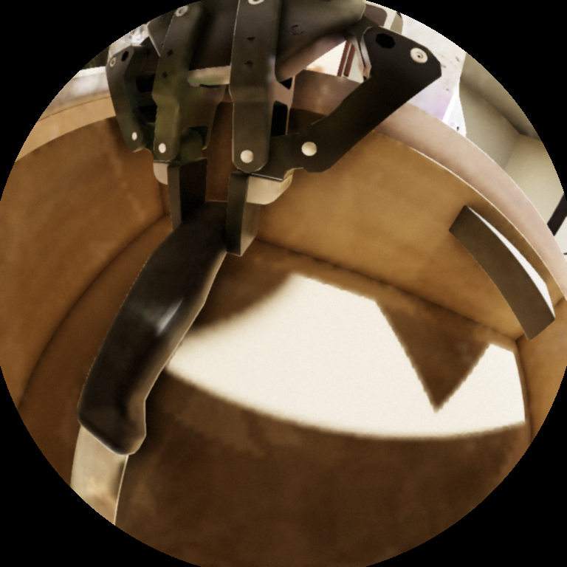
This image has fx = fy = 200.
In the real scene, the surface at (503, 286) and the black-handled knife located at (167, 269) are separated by 0.144 m, point to point.
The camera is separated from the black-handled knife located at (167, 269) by 0.066 m.
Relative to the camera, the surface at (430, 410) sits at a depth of 0.067 m.
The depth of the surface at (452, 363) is 0.085 m.
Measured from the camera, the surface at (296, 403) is 0.066 m away.
